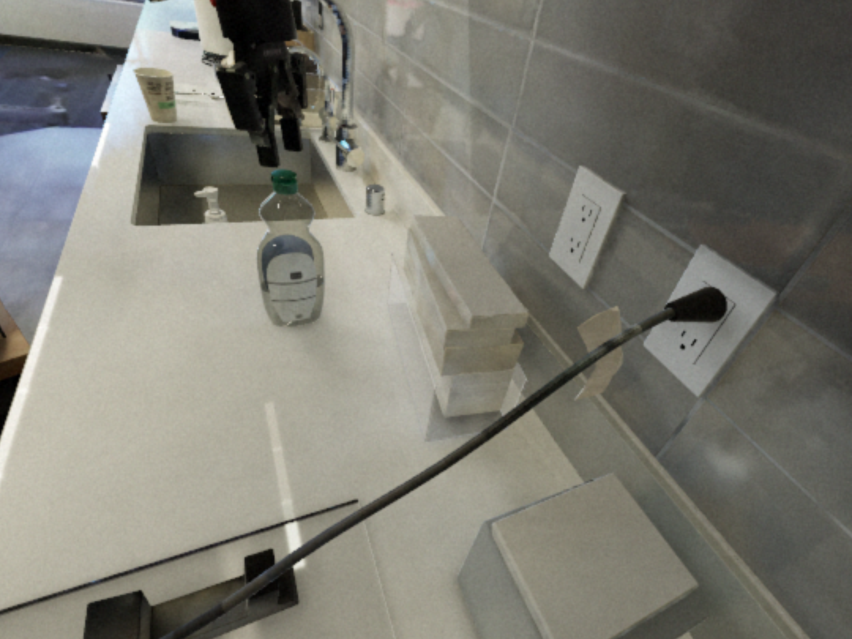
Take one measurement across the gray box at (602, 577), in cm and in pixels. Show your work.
Real size ≈ 18.4 cm
Opposite edges: (476, 628), (673, 549)
Size in the image = √((673 − 476)² + (628 − 549)²) = 212 px
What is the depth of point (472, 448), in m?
0.33
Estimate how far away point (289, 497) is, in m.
0.46
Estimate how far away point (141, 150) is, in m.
1.03
